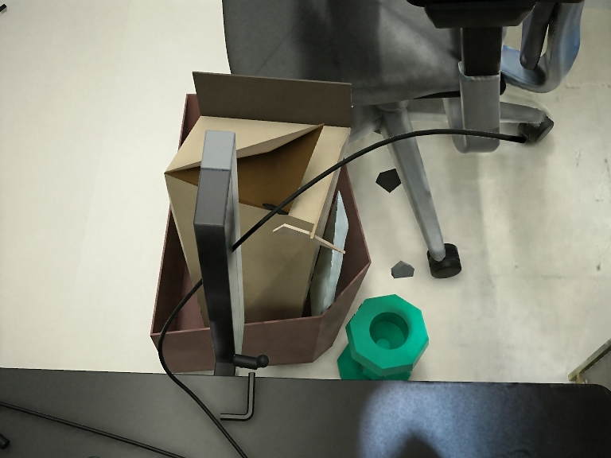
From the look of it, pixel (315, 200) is 40.8 in from the camera.
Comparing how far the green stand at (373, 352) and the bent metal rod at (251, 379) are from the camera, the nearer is the bent metal rod.
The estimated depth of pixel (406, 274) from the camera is 28.9 in.
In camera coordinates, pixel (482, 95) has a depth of 45.8 in.
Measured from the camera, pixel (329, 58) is 48.3 in away.
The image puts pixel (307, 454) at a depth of 30.0 in.
